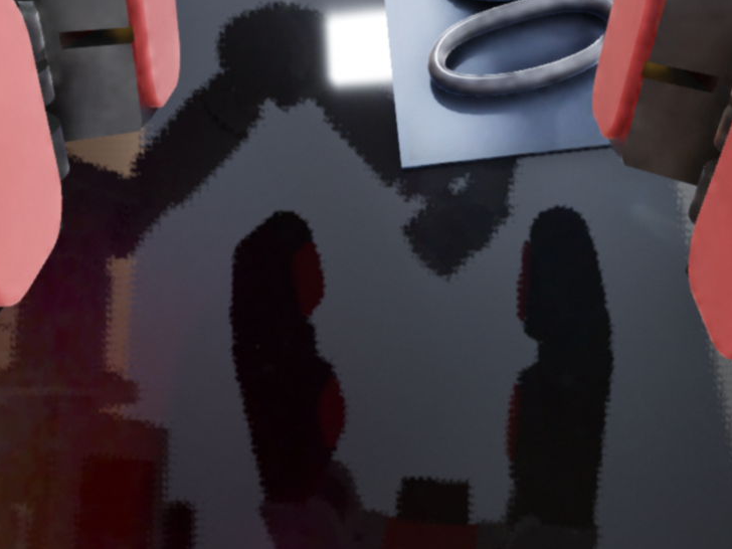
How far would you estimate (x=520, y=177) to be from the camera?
217 millimetres

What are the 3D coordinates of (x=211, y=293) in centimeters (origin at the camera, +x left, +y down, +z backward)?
(5.0, 0.6, -21.5)

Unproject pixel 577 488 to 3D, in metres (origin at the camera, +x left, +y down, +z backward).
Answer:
(-0.059, 0.060, -0.186)

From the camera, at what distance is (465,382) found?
0.20 meters

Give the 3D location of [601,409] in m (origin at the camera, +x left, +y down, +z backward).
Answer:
(-0.068, 0.039, -0.192)

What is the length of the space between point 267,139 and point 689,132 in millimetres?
145

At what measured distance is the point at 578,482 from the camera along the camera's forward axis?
0.19 m

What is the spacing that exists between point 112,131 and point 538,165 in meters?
0.14

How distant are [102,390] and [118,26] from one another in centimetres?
12.5

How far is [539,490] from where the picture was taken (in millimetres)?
187

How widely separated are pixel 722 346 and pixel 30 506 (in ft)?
0.65

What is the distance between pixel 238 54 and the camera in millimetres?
243

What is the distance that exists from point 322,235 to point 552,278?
0.07 metres

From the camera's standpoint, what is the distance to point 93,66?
124mm

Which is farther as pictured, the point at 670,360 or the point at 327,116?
the point at 327,116

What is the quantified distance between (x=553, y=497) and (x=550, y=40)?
0.15 metres

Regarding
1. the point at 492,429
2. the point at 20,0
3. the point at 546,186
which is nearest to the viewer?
the point at 20,0

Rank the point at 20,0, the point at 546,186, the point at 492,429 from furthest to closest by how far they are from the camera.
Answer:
the point at 546,186
the point at 492,429
the point at 20,0

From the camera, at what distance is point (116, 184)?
23.1 cm

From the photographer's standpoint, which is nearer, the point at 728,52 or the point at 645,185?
the point at 728,52

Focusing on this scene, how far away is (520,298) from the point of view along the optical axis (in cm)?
20.4

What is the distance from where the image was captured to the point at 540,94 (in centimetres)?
22.4

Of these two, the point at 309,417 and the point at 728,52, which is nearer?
the point at 728,52
